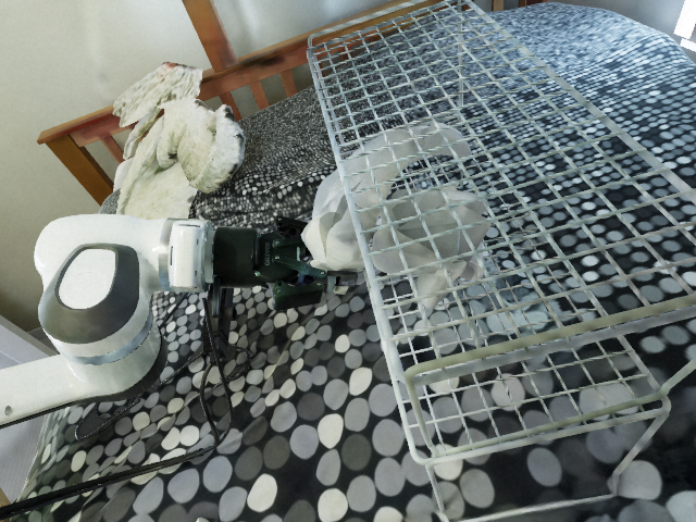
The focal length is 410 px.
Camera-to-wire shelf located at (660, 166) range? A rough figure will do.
It's 34 centimeters away.
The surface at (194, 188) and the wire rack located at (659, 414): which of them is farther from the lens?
My answer is the surface at (194, 188).
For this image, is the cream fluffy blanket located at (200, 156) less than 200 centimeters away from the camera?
Yes.
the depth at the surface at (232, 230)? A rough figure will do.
Close to 48 centimeters.
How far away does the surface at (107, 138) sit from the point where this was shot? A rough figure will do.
126 centimeters, roughly.
